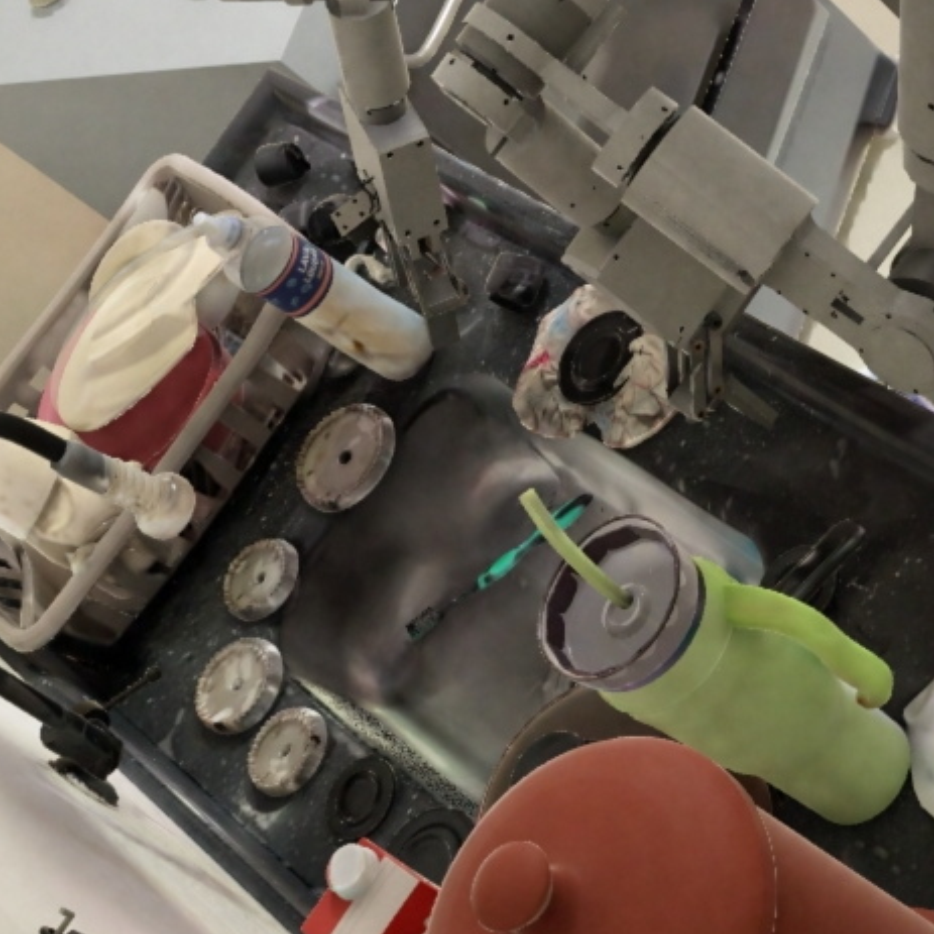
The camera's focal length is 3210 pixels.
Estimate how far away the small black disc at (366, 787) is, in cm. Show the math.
Actual span ≈ 6.8 cm
Opposite edges: (340, 840), (381, 758)
Span in pixels = √((381 - 340)² + (840 - 758)²) = 92 px
Distance from the camera = focal length · actual span / span in pixels = 3210 · 6.8 / 92 = 237.3 cm
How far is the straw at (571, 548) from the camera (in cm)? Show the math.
Actual span ≈ 9.7 cm
Opposite edges: (520, 494), (628, 608)
Span in pixels = √((628 - 520)² + (608 - 494)²) = 157 px
Distance from the camera = focal length · actual span / span in pixels = 3210 · 9.7 / 157 = 198.3 cm
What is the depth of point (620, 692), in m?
1.919
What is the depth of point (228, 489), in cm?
264.3
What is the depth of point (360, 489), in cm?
254.1
